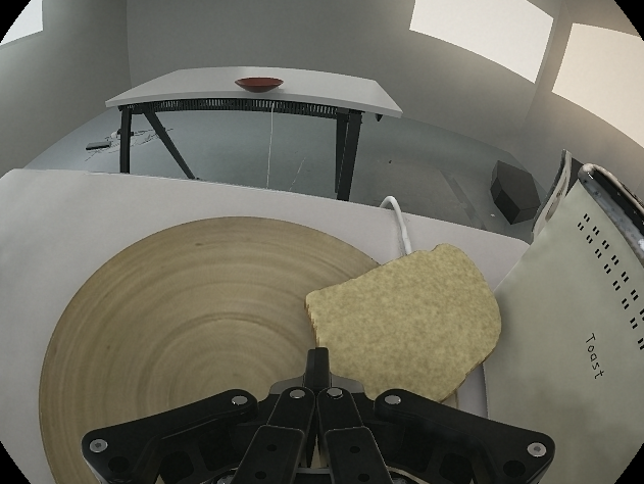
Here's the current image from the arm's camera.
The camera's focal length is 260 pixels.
1. If I'm looking through this camera, how far away is the spot at (x=268, y=385)? (Unit: centimeters) Just the number.
15.1
2. What distance is there between the spot at (x=145, y=354) and the spot at (x=567, y=239)? (Unit: centimeters) Just the number.
29.3
3. I'm checking: the spot at (x=168, y=406) further than 28 centimeters from the camera?
No
